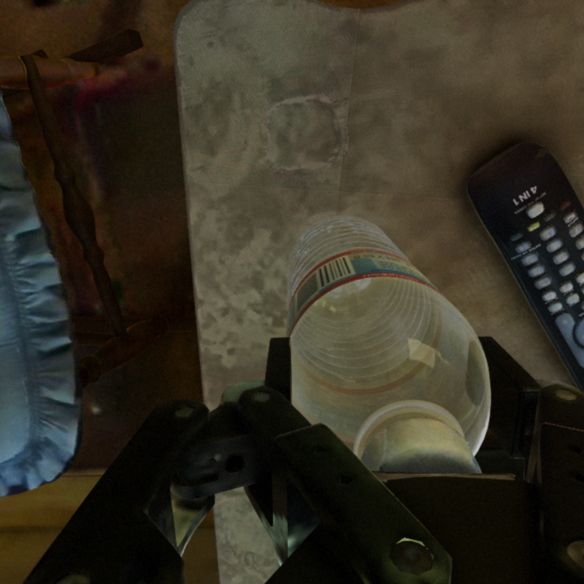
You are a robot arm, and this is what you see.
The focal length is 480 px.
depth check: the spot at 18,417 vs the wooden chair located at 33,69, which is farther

The wooden chair located at 33,69 sits farther back.

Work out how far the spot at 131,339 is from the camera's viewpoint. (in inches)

Approximately 25.9 inches.

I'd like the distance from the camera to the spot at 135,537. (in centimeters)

That's 7.8 centimeters.

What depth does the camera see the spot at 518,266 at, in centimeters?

Depth: 27.4 centimeters.

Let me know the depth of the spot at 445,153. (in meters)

The spot at 445,153 sits about 0.277 meters away.

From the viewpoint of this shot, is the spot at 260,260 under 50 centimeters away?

yes

